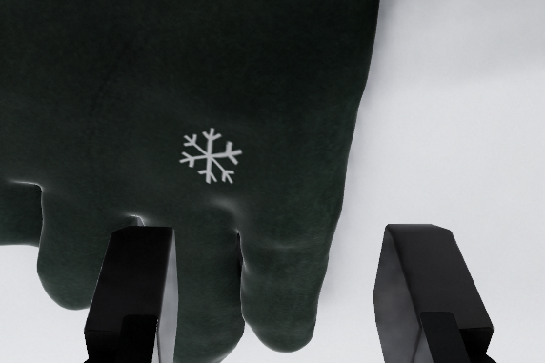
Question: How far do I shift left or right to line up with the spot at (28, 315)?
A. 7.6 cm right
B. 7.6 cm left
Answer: B

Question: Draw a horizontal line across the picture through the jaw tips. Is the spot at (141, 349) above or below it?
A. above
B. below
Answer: B

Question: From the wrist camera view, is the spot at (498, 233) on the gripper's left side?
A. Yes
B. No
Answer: B

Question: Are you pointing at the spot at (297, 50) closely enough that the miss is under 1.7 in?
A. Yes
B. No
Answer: A

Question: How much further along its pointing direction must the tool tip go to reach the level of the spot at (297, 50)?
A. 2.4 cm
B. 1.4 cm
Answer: A

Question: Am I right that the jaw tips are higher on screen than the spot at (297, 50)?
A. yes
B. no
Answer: B

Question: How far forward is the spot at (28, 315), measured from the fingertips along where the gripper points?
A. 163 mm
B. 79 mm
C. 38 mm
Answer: B

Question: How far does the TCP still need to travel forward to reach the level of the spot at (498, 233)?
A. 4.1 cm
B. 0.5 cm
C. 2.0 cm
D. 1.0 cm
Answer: A

